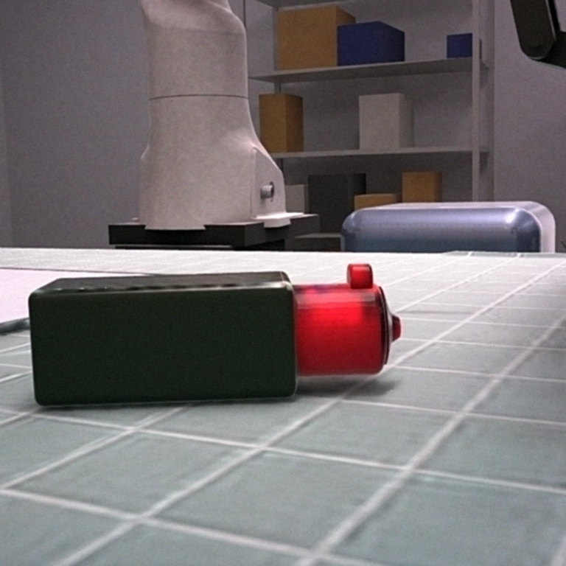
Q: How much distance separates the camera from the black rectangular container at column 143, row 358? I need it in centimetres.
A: 24.0 cm.
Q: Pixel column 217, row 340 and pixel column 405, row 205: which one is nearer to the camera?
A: Pixel column 217, row 340.
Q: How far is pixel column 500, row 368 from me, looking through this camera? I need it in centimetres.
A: 27.9 cm.
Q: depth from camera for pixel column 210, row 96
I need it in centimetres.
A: 86.9 cm.
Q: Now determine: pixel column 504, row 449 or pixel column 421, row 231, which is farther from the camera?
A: Pixel column 421, row 231.
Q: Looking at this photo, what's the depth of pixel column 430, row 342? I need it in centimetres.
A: 32.6 cm.
